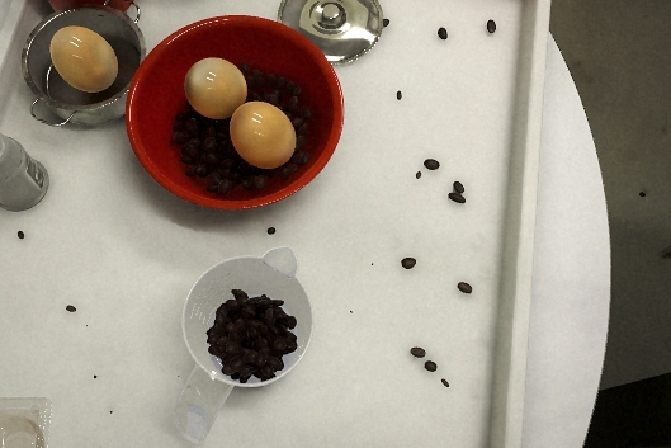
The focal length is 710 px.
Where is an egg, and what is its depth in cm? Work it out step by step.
Position in the image: (98, 72)
Endpoints: (57, 32), (110, 85)
Apparent span = sqrt((110 - 57)^2 + (85 - 32)^2) = 75 px
Actual span ≈ 5.8 cm
Depth = focal length * actual span / apparent span = 710 * 5.8 / 75 = 54.9 cm
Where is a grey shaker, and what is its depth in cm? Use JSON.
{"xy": [24, 178], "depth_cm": 52.8}
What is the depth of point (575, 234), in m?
0.563
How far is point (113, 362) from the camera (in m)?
0.517
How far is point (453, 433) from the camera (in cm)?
50.2
